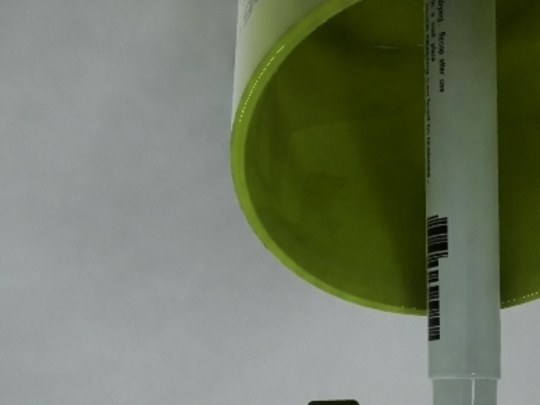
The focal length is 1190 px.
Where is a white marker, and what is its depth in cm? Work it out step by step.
Position in the image: (454, 252)
Opposite edges: (425, 193), (497, 192)
Size in pixels = √((497 − 425)² + (193 − 192)²) = 72 px
Actual size ≈ 1.4 cm
Distance = focal length × actual size ÷ size in pixels = 1190 × 1.4 ÷ 72 = 23.1 cm
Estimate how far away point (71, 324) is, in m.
0.393
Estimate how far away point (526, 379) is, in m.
0.415
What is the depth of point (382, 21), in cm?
30.7
